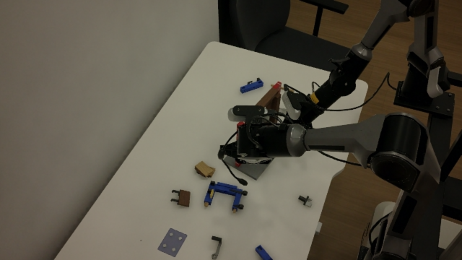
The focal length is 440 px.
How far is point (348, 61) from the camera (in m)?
1.08
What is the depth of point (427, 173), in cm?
64.7
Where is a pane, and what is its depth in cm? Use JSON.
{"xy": [175, 237], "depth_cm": 111.6}
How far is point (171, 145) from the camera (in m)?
1.32
